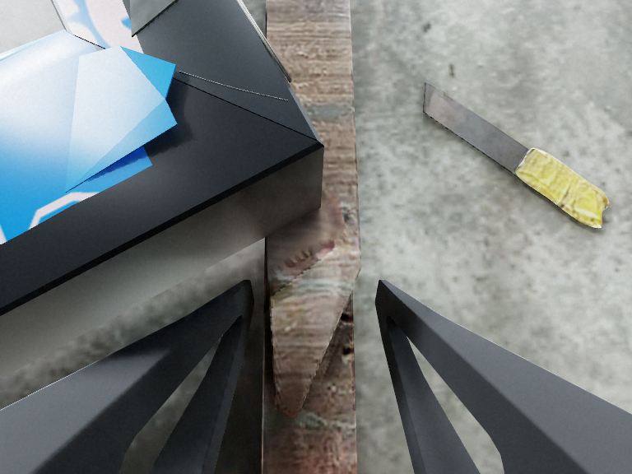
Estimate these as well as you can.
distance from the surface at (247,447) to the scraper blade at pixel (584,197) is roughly 219 millimeters
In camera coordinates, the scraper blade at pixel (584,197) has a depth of 112 millimeters.
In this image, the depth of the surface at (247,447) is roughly 103 millimeters.
